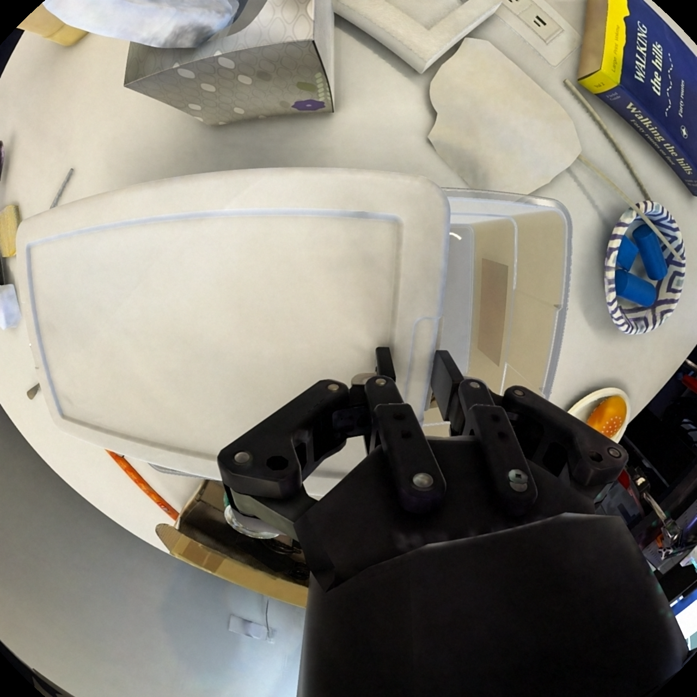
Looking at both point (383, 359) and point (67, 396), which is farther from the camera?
point (67, 396)

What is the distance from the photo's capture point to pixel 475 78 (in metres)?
0.184

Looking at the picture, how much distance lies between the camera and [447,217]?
0.138 metres

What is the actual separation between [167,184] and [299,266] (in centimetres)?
9.0

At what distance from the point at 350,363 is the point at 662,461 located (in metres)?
0.576

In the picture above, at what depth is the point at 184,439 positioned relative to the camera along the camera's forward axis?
0.200 metres

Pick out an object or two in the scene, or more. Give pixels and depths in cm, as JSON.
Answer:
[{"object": "orange strip", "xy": [124, 465], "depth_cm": 39.5}, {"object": "white power socket strip", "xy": [550, 51], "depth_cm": 17.0}, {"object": "blue blocks", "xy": [649, 260], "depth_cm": 22.8}, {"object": "flat white sheet", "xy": [522, 150], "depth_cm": 20.4}]

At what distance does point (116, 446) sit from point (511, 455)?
10.86 inches

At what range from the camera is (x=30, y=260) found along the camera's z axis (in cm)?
15.8

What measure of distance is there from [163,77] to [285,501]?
21.5 cm

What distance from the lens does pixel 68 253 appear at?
0.513 feet

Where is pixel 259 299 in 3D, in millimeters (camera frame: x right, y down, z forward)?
(-47, -26, 161)

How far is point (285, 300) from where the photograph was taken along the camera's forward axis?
0.528ft

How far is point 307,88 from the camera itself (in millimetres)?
166

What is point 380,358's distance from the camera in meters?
0.149

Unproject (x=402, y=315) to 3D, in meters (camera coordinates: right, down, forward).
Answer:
(0.027, -0.016, 0.156)

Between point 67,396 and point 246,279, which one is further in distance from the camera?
point 67,396

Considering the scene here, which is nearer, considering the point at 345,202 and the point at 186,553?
the point at 345,202
